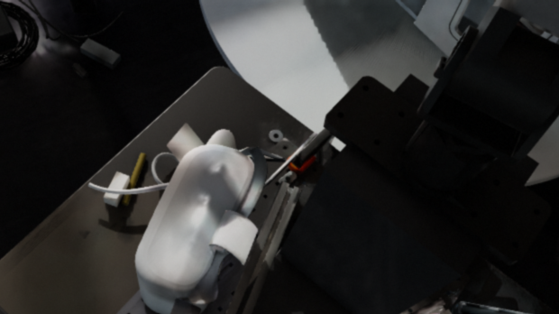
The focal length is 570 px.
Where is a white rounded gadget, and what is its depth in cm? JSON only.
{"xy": [201, 218], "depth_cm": 59.1}
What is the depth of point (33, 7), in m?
2.002
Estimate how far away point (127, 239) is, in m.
0.716
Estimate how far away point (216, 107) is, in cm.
80.9
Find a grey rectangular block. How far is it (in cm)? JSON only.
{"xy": [105, 58], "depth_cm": 191.5}
